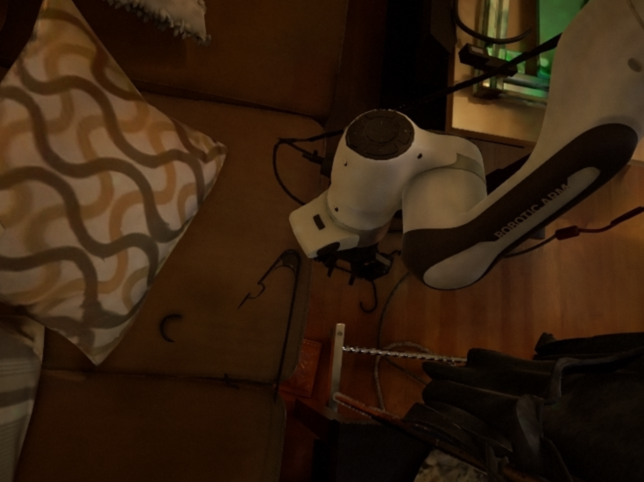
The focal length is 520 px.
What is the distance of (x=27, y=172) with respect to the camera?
2.424ft

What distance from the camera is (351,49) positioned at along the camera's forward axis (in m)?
1.68

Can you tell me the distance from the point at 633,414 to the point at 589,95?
36.8 cm

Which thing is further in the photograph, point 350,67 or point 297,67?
point 350,67

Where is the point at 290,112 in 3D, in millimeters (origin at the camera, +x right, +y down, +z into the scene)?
(-68, -280, 1127)

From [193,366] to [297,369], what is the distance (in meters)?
0.52

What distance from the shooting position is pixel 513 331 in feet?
5.34

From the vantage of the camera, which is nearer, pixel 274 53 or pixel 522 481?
pixel 522 481

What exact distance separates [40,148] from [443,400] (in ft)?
2.36

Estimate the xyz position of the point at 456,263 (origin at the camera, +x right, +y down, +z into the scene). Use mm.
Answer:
(136, 23, 525)

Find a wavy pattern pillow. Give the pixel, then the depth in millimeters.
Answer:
[89, 274], 805 millimeters

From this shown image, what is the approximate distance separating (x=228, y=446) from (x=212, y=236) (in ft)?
1.29

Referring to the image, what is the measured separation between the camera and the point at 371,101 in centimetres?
166.2

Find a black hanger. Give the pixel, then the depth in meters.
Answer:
[290,260], 1.051 meters

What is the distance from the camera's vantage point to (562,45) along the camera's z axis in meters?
0.44

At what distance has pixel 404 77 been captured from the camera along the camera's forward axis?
1546 mm

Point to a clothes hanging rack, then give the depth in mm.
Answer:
[336, 341], 1384 mm

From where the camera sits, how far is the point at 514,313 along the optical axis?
5.382ft

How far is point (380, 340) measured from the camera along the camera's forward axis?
152.7 centimetres

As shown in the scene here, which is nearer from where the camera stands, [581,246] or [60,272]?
[60,272]
